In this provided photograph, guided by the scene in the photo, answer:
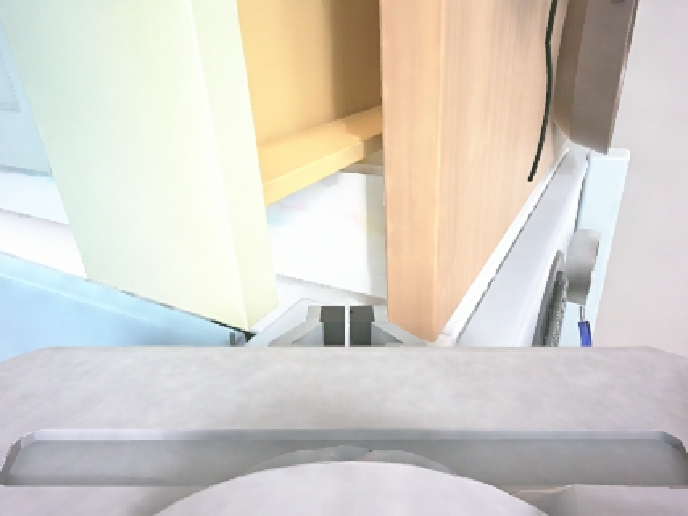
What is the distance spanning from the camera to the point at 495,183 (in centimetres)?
31.4

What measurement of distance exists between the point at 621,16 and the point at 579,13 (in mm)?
41

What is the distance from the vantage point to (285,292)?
0.341m

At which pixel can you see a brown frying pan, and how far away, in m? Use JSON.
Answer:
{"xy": [600, 54], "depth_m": 0.420}

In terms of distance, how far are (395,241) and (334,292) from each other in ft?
0.355

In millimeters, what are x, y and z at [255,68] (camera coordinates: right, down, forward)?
(-47, -101, 247)

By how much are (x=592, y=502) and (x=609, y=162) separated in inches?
26.18

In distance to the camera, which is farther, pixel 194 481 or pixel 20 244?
pixel 20 244

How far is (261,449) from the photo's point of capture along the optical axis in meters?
0.101

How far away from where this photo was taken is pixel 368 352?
0.132 metres

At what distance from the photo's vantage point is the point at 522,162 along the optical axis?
0.392m

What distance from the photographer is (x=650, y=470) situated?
0.312 ft

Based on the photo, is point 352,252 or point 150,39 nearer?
point 150,39

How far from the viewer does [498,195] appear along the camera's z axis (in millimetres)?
330

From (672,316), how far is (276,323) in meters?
0.898

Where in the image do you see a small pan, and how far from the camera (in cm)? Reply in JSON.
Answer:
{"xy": [577, 276], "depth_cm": 58.4}

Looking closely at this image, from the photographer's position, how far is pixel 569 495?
0.243 ft

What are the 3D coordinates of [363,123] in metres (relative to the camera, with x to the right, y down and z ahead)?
(0.013, -0.089, 0.306)

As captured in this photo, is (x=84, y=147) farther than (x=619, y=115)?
No
